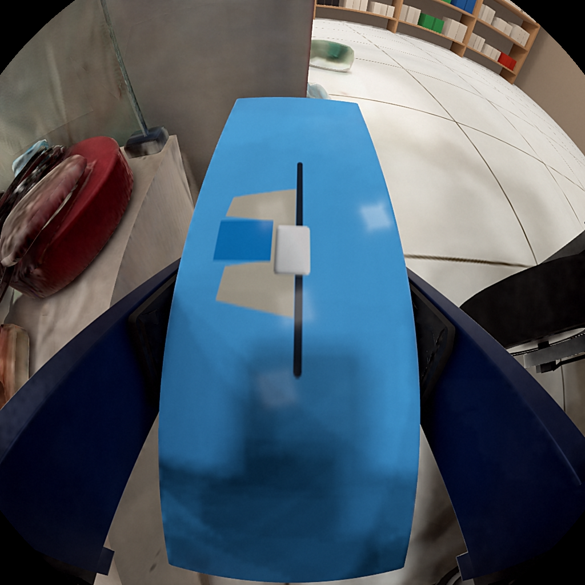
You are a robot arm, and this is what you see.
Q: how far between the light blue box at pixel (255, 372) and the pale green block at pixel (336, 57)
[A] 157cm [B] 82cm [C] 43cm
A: B
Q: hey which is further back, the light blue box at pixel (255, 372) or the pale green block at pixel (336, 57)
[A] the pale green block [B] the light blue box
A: A
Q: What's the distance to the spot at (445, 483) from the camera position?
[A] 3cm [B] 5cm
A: A
